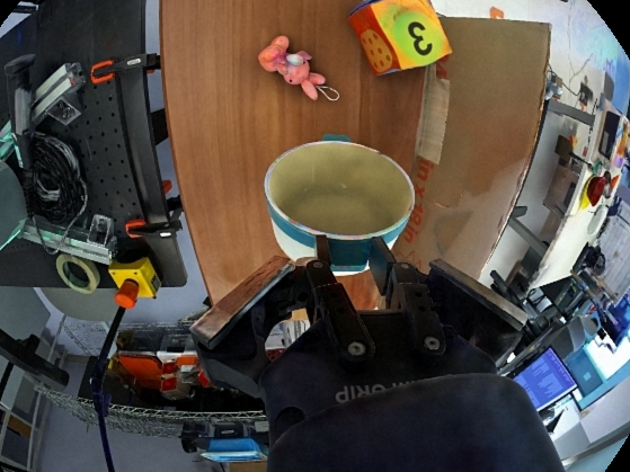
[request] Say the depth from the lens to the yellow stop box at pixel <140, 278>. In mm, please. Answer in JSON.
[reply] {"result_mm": 380}
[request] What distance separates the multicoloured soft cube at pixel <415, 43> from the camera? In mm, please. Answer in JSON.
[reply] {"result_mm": 200}
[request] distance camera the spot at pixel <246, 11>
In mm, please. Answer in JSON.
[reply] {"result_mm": 216}
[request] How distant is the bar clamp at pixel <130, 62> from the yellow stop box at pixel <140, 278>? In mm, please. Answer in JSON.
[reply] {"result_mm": 348}
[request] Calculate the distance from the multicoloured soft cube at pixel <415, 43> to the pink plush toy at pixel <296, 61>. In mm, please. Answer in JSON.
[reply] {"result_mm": 127}
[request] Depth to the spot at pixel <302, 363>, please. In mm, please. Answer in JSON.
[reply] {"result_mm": 72}
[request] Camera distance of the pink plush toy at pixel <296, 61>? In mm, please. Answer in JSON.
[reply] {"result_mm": 235}
